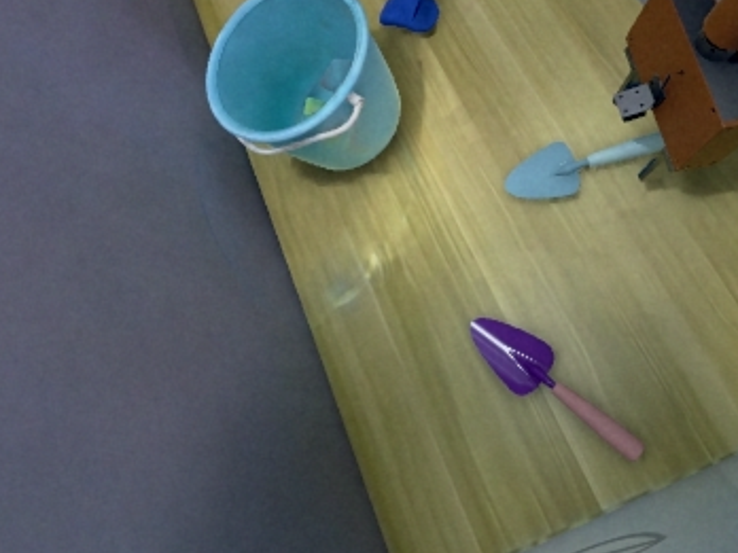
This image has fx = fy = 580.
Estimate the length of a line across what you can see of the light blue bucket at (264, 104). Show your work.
Actual size ≈ 20.5 cm
Edge pixels: (216, 117), (377, 48)
Apparent size = √((377 - 216)² + (117 - 48)²) = 175 px
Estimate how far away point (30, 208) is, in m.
0.44
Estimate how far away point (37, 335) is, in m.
0.39
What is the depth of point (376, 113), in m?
0.72
